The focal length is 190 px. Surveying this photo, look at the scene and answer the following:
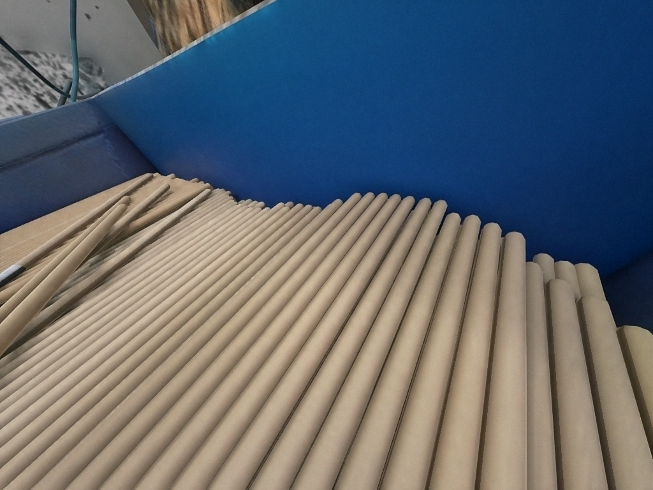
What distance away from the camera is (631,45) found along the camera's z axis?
42 mm

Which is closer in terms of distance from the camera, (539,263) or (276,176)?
(539,263)

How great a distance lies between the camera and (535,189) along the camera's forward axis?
6.7 cm

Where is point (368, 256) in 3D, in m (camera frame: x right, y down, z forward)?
(0.015, 0.004, 0.066)

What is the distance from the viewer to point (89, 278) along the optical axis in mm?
111

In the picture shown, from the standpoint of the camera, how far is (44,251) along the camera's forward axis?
13.7cm

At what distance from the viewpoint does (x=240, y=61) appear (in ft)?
0.29

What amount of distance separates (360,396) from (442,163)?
8.4 centimetres

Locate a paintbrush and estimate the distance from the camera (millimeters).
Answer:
(511,416), 34 millimeters

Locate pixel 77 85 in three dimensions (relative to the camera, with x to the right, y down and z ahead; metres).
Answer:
(-0.573, -0.367, 0.437)

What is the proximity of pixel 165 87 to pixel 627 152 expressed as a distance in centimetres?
22.5

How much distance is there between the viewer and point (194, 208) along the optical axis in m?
0.17

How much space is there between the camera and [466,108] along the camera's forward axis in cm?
6.2

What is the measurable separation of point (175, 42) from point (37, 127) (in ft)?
1.38

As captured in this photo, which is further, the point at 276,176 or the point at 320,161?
the point at 276,176

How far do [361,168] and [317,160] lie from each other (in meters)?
0.03

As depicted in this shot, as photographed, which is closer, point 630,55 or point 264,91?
point 630,55

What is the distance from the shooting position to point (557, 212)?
0.225 feet
